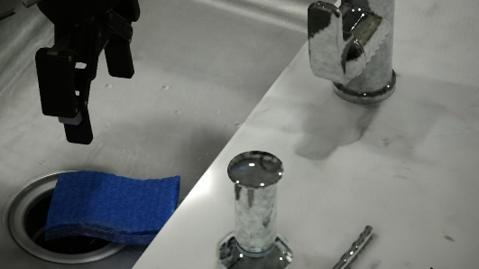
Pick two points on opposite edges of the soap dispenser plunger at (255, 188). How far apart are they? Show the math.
Real size ≈ 6.9 cm
Endpoints: (255, 150), (255, 248)
Size in the image = 248 − 150 = 98 px
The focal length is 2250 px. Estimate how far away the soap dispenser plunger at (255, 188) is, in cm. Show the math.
Depth = focal length × real size / size in the image = 2250 × 6.9 / 98 = 158.4 cm
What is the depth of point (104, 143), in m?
2.038
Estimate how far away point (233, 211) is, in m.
1.604
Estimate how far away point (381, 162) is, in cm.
164.3
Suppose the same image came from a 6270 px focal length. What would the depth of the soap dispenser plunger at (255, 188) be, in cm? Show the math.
Depth = focal length × real size / size in the image = 6270 × 6.9 / 98 = 441.5 cm
